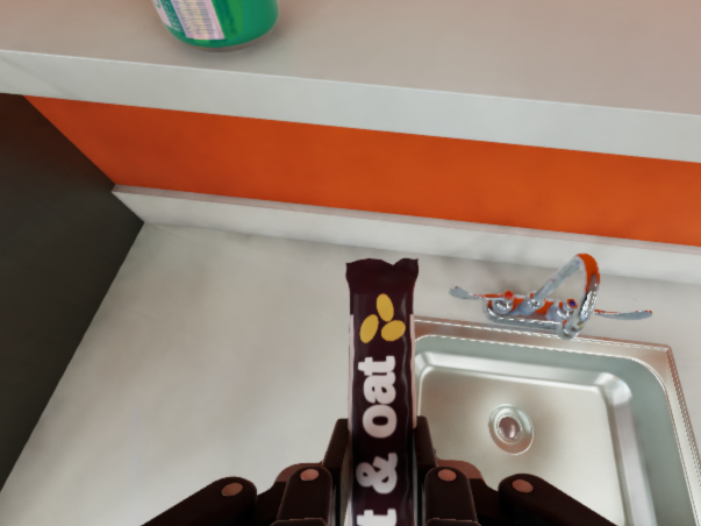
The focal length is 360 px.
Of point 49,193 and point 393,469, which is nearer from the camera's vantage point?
point 393,469

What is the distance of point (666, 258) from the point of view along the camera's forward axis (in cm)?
55.2

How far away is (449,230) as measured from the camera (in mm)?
596

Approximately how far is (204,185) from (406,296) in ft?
1.94

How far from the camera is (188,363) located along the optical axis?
640mm

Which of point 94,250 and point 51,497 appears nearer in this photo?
point 51,497

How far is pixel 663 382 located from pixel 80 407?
93.5cm

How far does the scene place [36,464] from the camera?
0.60m

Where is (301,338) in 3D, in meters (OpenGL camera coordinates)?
(-0.078, -0.126, -0.639)

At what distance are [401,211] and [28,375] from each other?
614 mm

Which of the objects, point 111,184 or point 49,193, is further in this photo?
point 111,184

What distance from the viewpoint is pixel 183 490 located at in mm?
563

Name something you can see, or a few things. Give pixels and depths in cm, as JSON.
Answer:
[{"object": "hot handle", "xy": [499, 300], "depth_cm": 58.6}, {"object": "dark wrapped candy bar", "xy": [378, 466], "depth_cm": 12.6}]

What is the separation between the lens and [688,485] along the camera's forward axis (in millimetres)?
491

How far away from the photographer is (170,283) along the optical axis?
70.8cm

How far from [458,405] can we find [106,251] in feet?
2.29

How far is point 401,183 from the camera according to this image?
53.1 centimetres

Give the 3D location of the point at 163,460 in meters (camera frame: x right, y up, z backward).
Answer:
(-0.269, -0.287, -0.582)
